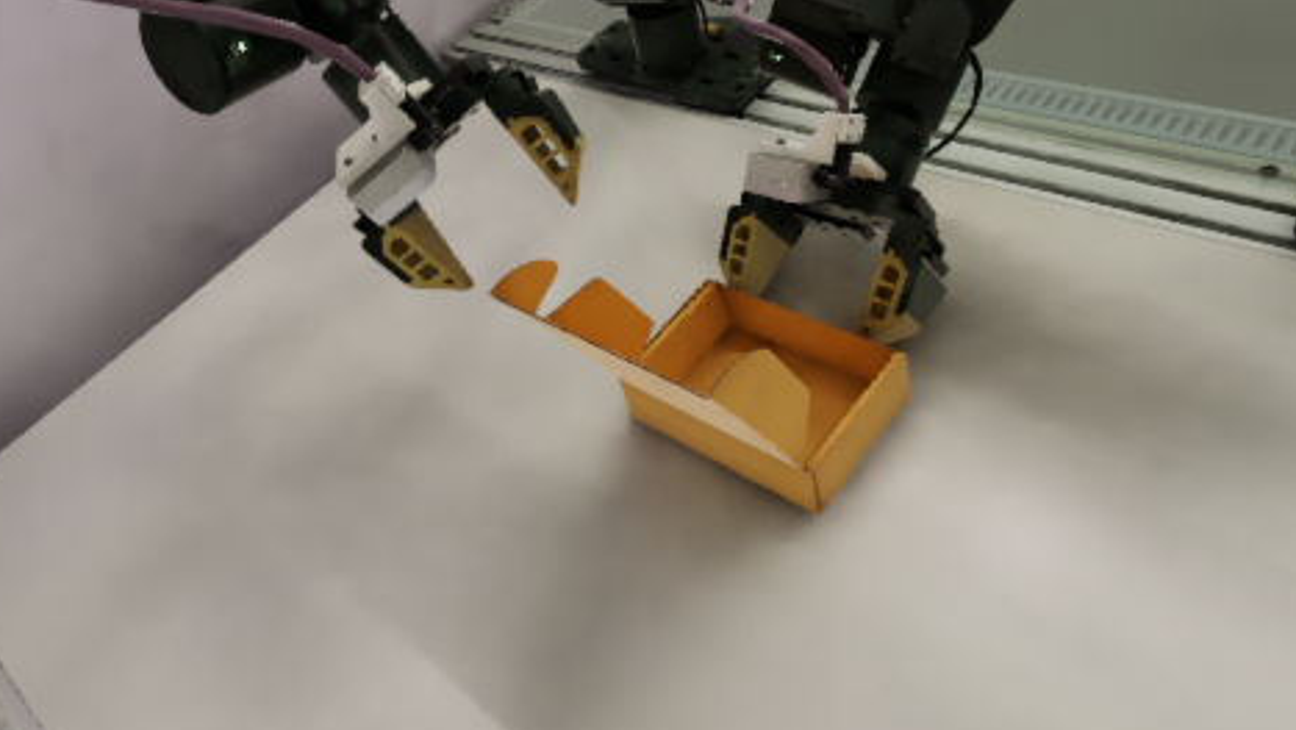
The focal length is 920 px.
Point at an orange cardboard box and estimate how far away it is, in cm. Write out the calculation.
Pixel: (831, 392)
Edges: (534, 261), (874, 441)
Span in pixels = √((874 - 534)² + (441 - 261)²) = 385 px
Real span ≈ 22.5 cm
Distance from the camera = focal length · real span / span in pixels = 920 · 22.5 / 385 = 53.8 cm
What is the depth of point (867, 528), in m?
0.53
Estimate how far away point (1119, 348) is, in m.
0.56
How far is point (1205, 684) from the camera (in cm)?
42.7
